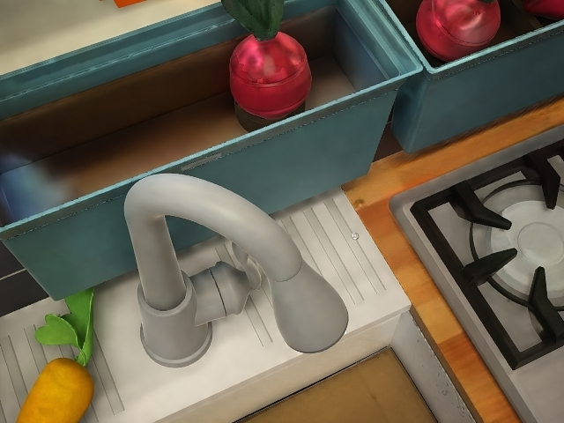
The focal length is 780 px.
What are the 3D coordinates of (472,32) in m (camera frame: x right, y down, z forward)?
(0.118, -0.111, 0.482)

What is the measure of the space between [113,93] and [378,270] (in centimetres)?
23.0

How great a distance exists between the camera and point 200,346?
534 mm

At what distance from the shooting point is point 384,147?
0.610m

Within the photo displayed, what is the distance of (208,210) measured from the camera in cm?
35.1

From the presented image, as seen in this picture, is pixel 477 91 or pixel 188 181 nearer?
pixel 188 181

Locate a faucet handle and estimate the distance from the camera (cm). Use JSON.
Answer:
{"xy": [233, 285], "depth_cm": 50.2}

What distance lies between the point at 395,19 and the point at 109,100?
0.181 meters

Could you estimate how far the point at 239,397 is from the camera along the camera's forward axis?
1.882 ft

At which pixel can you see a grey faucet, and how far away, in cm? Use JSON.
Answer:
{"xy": [295, 289], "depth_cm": 37.8}

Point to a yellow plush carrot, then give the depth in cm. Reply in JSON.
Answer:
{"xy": [46, 403], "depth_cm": 48.4}

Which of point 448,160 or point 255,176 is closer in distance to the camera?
point 255,176

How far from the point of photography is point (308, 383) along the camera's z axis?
0.629 m

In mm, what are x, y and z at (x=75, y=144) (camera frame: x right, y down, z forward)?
(-132, -42, 497)

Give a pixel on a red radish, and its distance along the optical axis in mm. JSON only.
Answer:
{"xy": [270, 68], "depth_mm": 458}

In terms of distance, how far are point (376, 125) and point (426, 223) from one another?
4.06 inches

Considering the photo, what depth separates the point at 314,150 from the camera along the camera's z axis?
488 mm

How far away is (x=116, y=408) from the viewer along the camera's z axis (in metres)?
0.523

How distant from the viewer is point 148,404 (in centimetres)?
52.5

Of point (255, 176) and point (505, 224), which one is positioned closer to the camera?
point (255, 176)

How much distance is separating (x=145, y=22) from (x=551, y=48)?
105.9 centimetres
